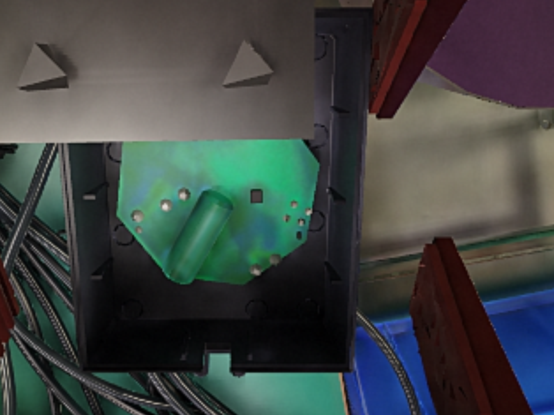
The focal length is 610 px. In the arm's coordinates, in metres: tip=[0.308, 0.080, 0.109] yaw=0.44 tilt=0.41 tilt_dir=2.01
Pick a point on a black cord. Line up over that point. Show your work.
Black cord: pixel (404, 382)
Going straight down, the gripper lands at: (217, 238)
Offset right in the picture ≈ 0.096 m
Offset up in the picture ≈ -0.134 m
Picture right, in the arm's axes = (cos(yaw), sin(yaw)) = (cos(0.44), sin(0.44)) = (0.905, 0.426)
Picture up, in the arm's axes = (-sin(yaw), cos(yaw)) = (-0.426, 0.905)
Move = offset right × picture right + offset up × picture up = 0.096 × (0.905, 0.426) + (-0.134) × (-0.426, 0.905) = (0.144, -0.080) m
Target = tip + move = (0.308, 0.080) + (0.144, -0.080) = (0.452, 0.000) m
Distance to move = √(0.144² + (-0.080)²) = 0.165 m
Lined up to begin with (within 0.02 m)? 0.165 ≥ 0.02, so no
